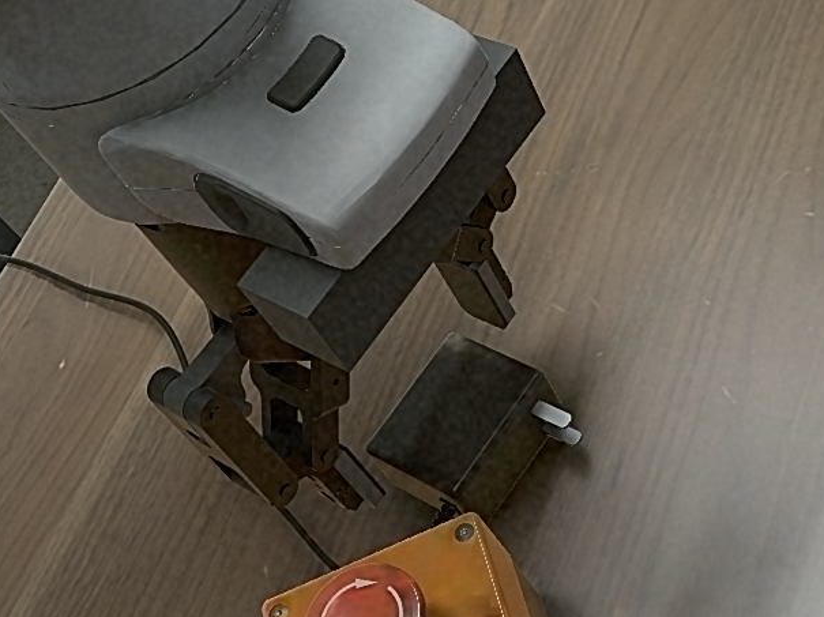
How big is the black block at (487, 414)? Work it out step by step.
True size ≈ 6.6 cm
Edges: (410, 492), (535, 367)
Size in the image = √((535 - 410)² + (492 - 367)²) = 177 px
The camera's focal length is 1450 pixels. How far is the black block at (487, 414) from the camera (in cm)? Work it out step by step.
Depth = focal length × true size / size in the image = 1450 × 6.6 / 177 = 54.1 cm
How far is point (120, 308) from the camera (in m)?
0.643
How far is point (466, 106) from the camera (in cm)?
34.9
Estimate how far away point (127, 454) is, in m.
0.598
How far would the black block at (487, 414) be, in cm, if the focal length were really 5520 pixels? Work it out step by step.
Depth = focal length × true size / size in the image = 5520 × 6.6 / 177 = 205.8 cm
